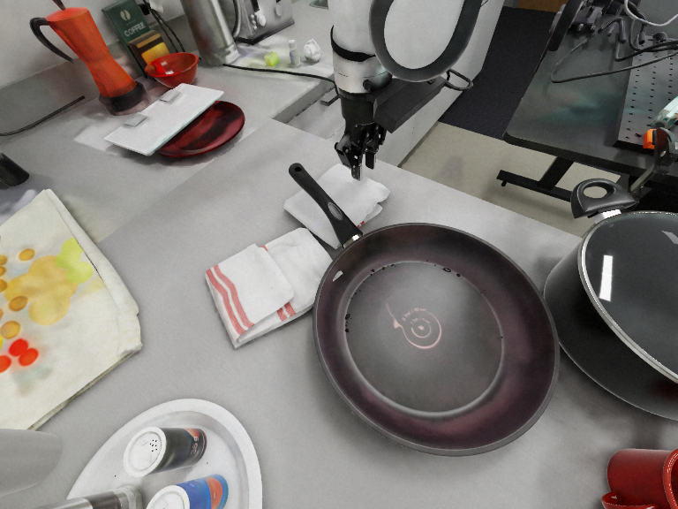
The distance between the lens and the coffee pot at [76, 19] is six hundred fifty-four millimetres.
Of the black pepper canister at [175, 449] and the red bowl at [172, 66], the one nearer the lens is the black pepper canister.
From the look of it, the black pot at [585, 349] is three hundred twenty-nine millimetres from the camera.
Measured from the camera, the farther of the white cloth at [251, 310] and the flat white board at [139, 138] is the flat white board.
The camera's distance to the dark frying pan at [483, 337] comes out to three hundred ninety-two millimetres.
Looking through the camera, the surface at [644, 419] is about three hundred thirty millimetres away.
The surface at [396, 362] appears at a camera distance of three hundred eighty millimetres.
